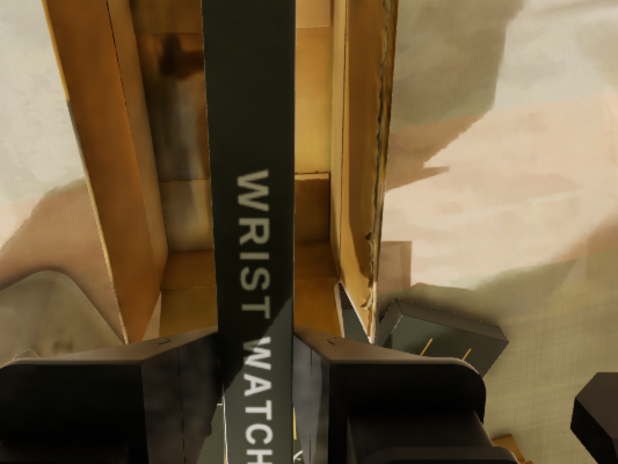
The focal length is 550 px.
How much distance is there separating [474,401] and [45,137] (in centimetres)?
31.0

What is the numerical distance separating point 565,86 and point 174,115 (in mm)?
245

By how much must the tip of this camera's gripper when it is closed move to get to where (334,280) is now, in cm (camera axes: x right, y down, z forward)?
(3.1, -0.3, 17.4)

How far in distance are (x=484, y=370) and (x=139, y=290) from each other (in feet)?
0.95

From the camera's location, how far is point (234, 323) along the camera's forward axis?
0.15 meters

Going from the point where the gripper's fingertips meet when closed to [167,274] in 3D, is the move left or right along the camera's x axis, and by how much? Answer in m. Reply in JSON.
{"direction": "left", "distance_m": 0.077}

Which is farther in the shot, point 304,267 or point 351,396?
point 304,267

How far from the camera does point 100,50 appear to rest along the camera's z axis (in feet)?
0.80

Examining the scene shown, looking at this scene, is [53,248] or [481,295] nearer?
[53,248]

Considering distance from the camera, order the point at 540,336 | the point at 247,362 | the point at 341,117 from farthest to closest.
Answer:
the point at 540,336, the point at 341,117, the point at 247,362

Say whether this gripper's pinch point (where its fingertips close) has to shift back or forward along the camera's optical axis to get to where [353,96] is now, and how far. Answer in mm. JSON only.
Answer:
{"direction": "forward", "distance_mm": 100}

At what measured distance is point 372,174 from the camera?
0.26 metres

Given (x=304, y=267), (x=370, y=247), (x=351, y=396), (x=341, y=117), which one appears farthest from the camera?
(x=304, y=267)

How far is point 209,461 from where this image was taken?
1.515ft

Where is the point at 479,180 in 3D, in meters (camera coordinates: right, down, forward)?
(0.116, -0.035, 0.377)

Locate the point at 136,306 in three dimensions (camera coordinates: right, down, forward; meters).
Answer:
(-0.092, 0.040, 0.291)

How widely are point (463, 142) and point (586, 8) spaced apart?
101mm

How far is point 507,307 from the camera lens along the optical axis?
446mm

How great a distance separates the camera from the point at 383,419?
99 millimetres

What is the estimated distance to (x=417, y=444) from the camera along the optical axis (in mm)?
92

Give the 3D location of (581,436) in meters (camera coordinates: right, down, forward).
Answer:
(0.042, 0.032, 0.087)

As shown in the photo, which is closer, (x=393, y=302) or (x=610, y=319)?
(x=393, y=302)

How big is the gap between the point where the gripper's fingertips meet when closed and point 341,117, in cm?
16.0

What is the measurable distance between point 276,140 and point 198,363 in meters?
0.06

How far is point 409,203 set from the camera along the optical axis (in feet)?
1.25

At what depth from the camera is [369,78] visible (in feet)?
0.81

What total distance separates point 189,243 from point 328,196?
0.10m
